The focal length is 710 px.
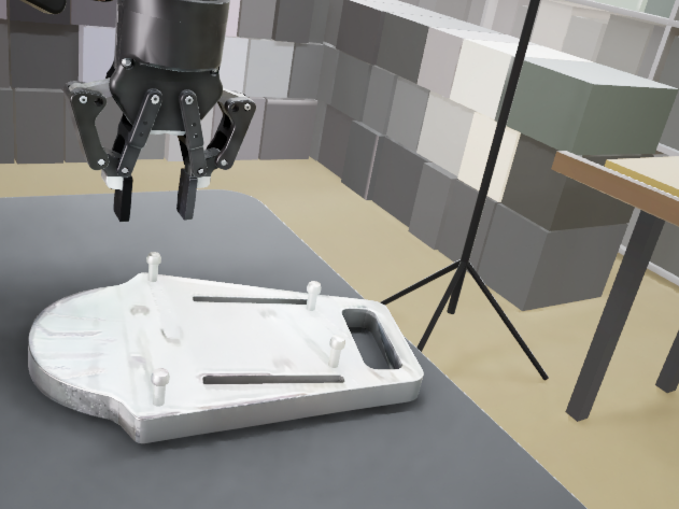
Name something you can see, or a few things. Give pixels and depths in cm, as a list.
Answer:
- metal plate [225, 351]: 51.0 cm

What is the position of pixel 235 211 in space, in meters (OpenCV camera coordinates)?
(-0.117, -0.048, 0.794)

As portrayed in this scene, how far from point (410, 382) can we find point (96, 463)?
0.726ft

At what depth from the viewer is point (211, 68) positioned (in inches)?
19.46

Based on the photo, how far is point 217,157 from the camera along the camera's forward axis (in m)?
0.551

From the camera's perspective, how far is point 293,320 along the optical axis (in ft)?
1.854

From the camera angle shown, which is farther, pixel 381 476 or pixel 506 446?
pixel 506 446

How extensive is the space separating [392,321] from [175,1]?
297mm

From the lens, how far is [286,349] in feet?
1.726

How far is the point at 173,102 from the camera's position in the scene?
51.4 centimetres

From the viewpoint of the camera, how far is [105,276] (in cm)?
61.7

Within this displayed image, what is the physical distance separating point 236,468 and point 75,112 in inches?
10.23

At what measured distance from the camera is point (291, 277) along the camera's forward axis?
0.674m

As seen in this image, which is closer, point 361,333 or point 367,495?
point 367,495

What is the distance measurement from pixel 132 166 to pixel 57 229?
0.206m

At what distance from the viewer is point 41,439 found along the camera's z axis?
0.428 metres

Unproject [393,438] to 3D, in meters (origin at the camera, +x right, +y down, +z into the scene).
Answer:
(0.037, 0.126, 0.485)

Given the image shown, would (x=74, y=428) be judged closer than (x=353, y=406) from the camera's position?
Yes
